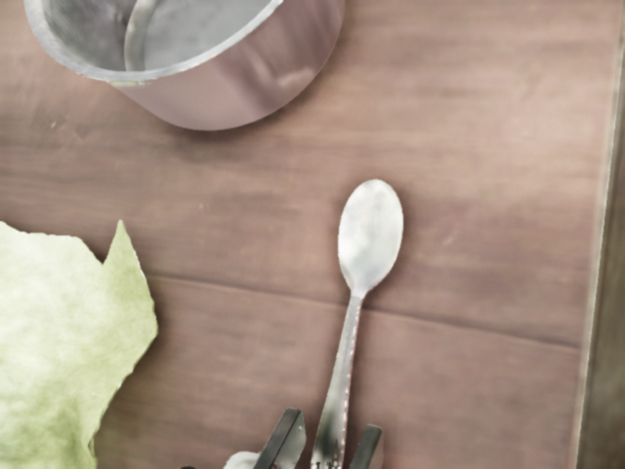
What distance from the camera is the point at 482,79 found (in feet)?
1.038

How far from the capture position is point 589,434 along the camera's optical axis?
93.2cm

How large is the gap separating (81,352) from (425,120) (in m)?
0.203

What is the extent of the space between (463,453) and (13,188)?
0.965 ft

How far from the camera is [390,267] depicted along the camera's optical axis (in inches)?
11.58

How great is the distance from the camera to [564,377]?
0.870ft

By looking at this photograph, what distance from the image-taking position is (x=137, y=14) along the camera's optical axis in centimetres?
38.3

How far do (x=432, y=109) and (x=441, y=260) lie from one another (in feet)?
0.252

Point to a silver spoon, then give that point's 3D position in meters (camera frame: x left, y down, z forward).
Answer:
(357, 258), at (-0.021, 0.011, 0.305)

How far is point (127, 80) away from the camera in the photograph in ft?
0.899

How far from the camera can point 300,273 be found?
31.5cm

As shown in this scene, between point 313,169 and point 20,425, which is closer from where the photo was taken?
point 20,425

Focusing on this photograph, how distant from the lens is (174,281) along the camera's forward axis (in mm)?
335

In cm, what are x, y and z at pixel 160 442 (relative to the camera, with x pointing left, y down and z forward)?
(7.3, 9.9, 31.0)

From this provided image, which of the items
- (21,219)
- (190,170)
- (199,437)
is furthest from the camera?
(21,219)

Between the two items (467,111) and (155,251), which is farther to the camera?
(155,251)

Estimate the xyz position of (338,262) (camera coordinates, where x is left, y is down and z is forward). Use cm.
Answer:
(-1.2, 1.3, 31.0)

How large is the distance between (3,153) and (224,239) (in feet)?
0.548
